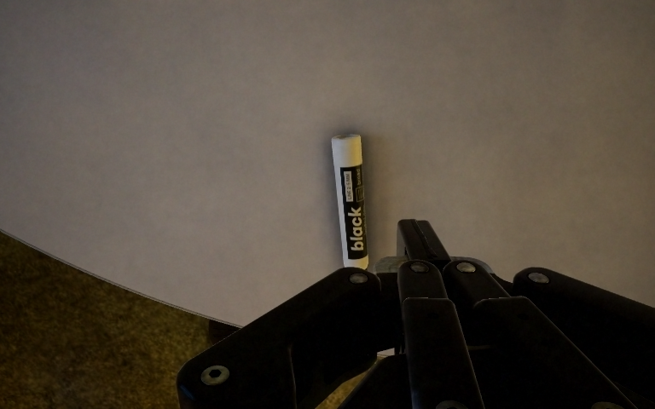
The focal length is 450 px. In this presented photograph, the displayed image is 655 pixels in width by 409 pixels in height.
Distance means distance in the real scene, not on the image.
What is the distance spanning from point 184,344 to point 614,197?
1.125m

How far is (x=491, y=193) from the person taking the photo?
11.91 inches

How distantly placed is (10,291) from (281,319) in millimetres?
1330

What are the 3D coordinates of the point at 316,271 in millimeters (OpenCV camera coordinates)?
(-8, 48, 321)

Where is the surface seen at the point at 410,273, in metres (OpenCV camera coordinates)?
(0.023, 0.019, 0.123)

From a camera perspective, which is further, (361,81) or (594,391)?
(361,81)

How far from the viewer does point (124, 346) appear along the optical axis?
1.194 m

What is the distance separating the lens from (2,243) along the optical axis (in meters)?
1.102

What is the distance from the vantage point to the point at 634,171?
0.975 ft

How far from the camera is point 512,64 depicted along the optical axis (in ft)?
0.906

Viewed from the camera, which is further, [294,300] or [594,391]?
[294,300]

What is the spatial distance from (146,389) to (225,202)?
1.151 meters

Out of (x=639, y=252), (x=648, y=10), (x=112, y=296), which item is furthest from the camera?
(x=112, y=296)

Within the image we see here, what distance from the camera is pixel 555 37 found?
10.68 inches

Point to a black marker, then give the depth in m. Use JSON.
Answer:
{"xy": [343, 155], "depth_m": 0.277}

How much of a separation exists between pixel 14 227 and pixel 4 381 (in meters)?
1.233

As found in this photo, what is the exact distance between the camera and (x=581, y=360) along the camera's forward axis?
83 mm

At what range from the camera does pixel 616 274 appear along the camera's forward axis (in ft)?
1.053
